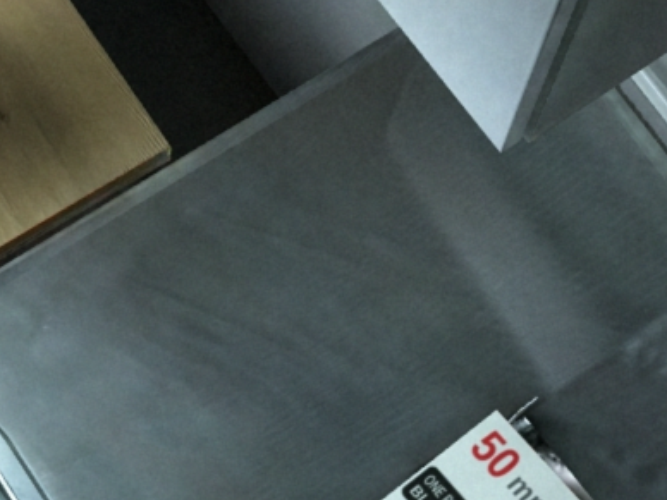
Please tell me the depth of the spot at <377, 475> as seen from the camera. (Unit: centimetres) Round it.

About 177 cm

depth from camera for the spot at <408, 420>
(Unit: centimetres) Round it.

About 178 cm

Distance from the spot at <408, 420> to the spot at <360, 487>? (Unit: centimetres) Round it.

About 7 cm

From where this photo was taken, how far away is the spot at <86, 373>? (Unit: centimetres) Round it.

About 177 cm

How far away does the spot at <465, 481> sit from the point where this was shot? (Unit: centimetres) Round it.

About 169 cm

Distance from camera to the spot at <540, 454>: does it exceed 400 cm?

No

